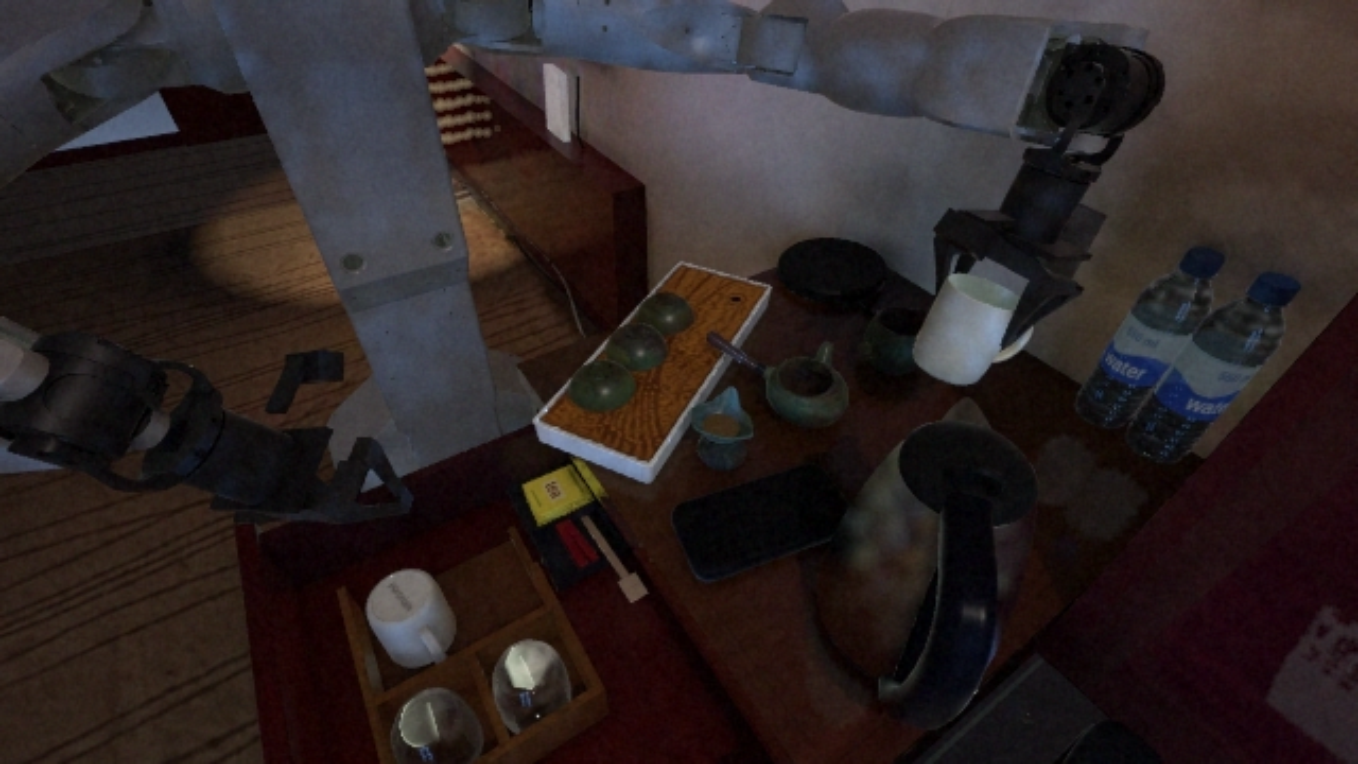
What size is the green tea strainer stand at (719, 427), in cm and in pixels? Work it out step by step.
Real size ~ 7.8 cm
Endpoints: (706, 401), (738, 464)
Size in the image = sqrt((738 - 706)**2 + (464 - 401)**2) = 71 px
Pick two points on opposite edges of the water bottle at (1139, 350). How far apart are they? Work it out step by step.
Real size ~ 19.8 cm
Endpoints: (1087, 421), (1194, 275)
Size in the image = sqrt((1194 - 1087)**2 + (421 - 275)**2) = 181 px
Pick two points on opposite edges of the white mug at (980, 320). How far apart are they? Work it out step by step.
Real size ~ 11.1 cm
Endpoints: (950, 382), (999, 285)
Size in the image = sqrt((999 - 950)**2 + (382 - 285)**2) = 109 px
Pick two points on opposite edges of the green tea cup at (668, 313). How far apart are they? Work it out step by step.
Real size ~ 7.2 cm
Endpoints: (644, 301), (691, 325)
Size in the image = sqrt((691 - 644)**2 + (325 - 301)**2) = 53 px
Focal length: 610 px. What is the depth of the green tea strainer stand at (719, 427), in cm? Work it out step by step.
Depth = focal length * real size / size in the image = 610 * 7.8 / 71 = 67.0 cm
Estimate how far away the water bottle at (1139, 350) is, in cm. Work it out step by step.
Depth = focal length * real size / size in the image = 610 * 19.8 / 181 = 66.7 cm
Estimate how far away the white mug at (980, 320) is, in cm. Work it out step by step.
Depth = focal length * real size / size in the image = 610 * 11.1 / 109 = 62.1 cm
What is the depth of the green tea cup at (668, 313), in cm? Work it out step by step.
Depth = focal length * real size / size in the image = 610 * 7.2 / 53 = 82.9 cm
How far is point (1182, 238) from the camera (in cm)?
64.5
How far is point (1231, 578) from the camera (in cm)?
43.5
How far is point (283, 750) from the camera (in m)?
0.54
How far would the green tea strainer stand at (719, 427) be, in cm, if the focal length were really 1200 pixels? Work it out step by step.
Depth = focal length * real size / size in the image = 1200 * 7.8 / 71 = 131.8 cm
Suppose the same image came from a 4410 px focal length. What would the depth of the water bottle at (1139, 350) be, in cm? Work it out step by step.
Depth = focal length * real size / size in the image = 4410 * 19.8 / 181 = 482.4 cm
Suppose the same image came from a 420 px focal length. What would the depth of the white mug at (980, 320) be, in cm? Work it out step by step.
Depth = focal length * real size / size in the image = 420 * 11.1 / 109 = 42.8 cm
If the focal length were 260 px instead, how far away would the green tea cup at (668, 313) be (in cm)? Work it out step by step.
Depth = focal length * real size / size in the image = 260 * 7.2 / 53 = 35.3 cm
